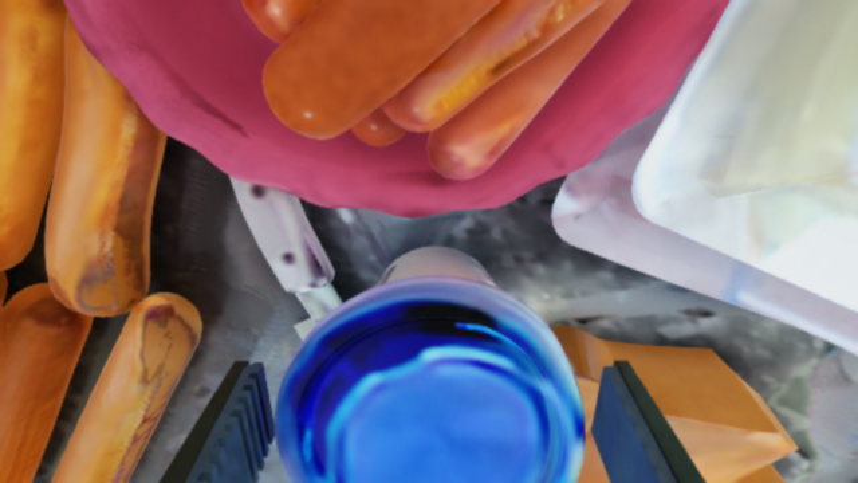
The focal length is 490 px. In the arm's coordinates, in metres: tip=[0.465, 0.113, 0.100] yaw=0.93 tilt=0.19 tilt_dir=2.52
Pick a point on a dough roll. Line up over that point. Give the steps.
Dough roll: pixel (138, 393)
Where the gripper would land: (431, 287)
Offset right in the image: about -0.114 m
Offset up in the image: about -0.034 m
Image right, in the arm's axes = (cos(yaw), sin(yaw)) = (cos(0.93), sin(0.93)) = (0.598, 0.802)
Image up, in the arm's axes = (-sin(yaw), cos(yaw)) = (-0.802, 0.598)
Move = offset right * image right + offset up * image up = -0.114 * (0.598, 0.802) + (-0.034) * (-0.802, 0.598) = (-0.041, -0.112) m
New position = tip + move = (0.465, 0.113) + (-0.041, -0.112) = (0.424, 0.001) m
Distance to move = sqrt((-0.041)^2 + (-0.112)^2) = 0.119 m
Already lined up (within 0.02 m)? 0.119 >= 0.02, so no
